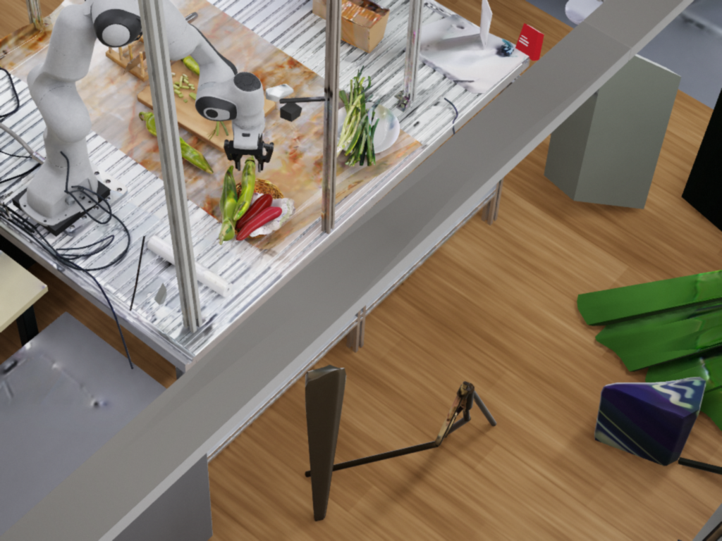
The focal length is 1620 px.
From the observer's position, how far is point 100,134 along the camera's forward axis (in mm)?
4630

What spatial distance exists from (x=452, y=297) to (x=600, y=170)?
63.7cm

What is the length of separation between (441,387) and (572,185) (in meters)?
0.838

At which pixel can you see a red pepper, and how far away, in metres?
(266, 214), 4.394 metres

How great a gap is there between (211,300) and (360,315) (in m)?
0.792

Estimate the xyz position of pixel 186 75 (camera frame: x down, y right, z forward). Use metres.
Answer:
(-0.575, -0.513, 4.762)

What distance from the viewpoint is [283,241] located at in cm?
441.6

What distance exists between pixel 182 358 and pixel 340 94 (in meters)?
1.003

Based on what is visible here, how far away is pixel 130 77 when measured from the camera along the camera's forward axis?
477.3cm

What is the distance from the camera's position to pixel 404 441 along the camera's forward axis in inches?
193.56

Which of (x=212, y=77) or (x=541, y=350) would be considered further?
(x=541, y=350)

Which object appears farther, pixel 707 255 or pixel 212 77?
pixel 707 255

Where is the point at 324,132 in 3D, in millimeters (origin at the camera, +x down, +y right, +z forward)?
(-353, -93, 4132)

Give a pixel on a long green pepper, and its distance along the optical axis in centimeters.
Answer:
(188, 152), 456.5 centimeters

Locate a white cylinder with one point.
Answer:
(216, 281)

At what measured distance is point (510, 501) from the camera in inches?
189.01

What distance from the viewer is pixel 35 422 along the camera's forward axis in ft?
13.686

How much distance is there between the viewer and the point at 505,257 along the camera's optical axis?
5.370 meters

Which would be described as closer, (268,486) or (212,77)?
(212,77)

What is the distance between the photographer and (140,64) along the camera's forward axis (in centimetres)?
472.2
